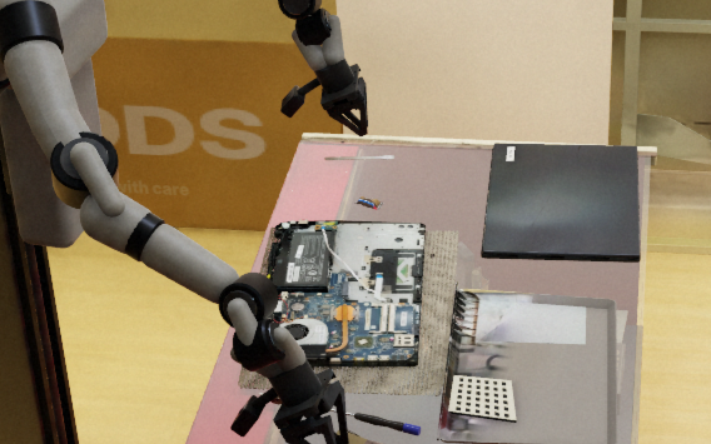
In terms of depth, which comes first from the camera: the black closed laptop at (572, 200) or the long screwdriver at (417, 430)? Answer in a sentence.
Of the black closed laptop at (572, 200) and the long screwdriver at (417, 430), the shallower in depth is the long screwdriver.

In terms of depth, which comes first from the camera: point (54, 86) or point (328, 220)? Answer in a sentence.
Of point (54, 86) and point (328, 220), the shallower in depth is point (54, 86).

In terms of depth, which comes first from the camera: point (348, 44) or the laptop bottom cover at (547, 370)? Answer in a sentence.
Of point (348, 44) and the laptop bottom cover at (547, 370), the shallower in depth is the laptop bottom cover at (547, 370).

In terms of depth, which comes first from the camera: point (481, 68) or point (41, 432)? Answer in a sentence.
Of point (481, 68) and point (41, 432), the shallower in depth is point (41, 432).

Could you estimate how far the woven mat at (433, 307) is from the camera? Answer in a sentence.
The camera sees the woven mat at (433, 307) at a depth of 2.71 m.

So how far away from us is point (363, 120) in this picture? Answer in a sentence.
From the lens, point (363, 120) is about 3.04 m away.

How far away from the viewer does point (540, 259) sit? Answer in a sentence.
From the viewpoint of this photo, point (540, 259) is 2.77 m away.

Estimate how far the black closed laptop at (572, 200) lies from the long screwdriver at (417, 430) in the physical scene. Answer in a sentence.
The distance separating the long screwdriver at (417, 430) and the black closed laptop at (572, 200) is roughly 0.62 m.

